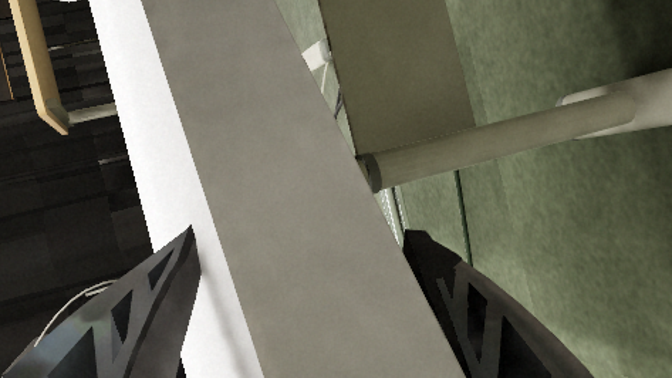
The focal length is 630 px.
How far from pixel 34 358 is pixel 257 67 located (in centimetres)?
5.4

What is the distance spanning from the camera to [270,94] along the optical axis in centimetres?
9.6

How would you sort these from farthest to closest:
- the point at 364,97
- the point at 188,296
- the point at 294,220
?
the point at 364,97 > the point at 188,296 > the point at 294,220

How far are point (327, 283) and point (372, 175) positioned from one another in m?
0.552

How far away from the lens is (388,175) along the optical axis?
0.638 metres

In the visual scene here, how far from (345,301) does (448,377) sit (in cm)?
1.5

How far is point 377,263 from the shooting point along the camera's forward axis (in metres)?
0.082

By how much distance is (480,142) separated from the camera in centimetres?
67.1

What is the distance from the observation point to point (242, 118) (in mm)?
93

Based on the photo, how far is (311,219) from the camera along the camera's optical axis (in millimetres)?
85

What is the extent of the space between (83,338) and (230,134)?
3.7 centimetres

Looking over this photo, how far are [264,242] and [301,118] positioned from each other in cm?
2.2

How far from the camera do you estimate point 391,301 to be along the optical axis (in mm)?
79

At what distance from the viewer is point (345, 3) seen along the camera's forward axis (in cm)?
67.5

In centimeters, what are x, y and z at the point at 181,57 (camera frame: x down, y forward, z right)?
(-2.1, 9.8, -2.5)

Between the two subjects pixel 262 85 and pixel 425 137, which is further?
pixel 425 137

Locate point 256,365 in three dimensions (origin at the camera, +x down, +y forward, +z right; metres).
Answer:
(0.021, 0.076, -0.010)

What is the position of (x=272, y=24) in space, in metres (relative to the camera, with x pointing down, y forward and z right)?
(-0.028, 0.105, -0.011)

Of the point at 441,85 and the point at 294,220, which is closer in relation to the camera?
the point at 294,220

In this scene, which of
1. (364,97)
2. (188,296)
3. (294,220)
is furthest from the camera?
(364,97)

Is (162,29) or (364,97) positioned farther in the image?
(364,97)

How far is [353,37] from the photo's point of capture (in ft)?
2.219

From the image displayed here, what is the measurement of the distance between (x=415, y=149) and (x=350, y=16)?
16.4 cm
